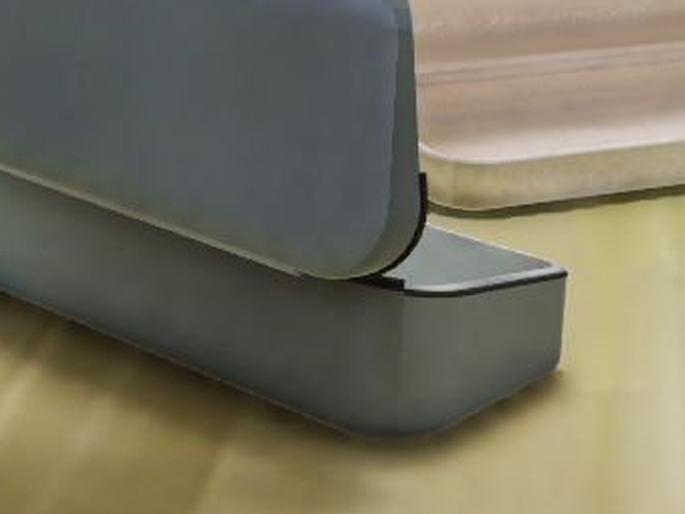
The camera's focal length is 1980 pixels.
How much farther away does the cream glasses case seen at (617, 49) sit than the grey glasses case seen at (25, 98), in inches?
6.7
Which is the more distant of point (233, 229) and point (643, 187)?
point (643, 187)
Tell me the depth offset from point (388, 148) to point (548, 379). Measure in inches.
2.3
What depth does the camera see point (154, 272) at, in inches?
15.1
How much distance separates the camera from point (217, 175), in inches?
13.8
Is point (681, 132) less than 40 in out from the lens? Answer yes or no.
yes
